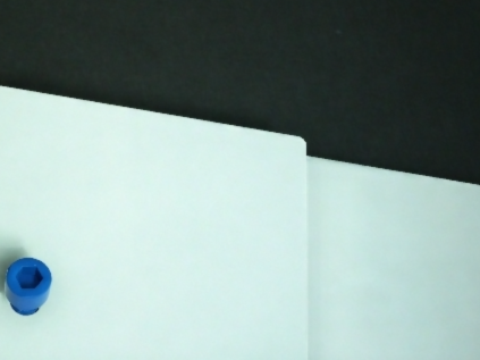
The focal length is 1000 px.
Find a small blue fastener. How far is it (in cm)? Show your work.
Location: (26, 278)
Edge pixels: (4, 286), (50, 286)
Size in the image = 50 - 4 = 46 px
Physical size ≈ 1.3 cm
Depth = focal length · physical size / size in the image = 1000 · 1.3 / 46 = 28.3 cm
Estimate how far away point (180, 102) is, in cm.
36.3
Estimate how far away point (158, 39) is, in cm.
37.8
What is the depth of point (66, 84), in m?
0.360
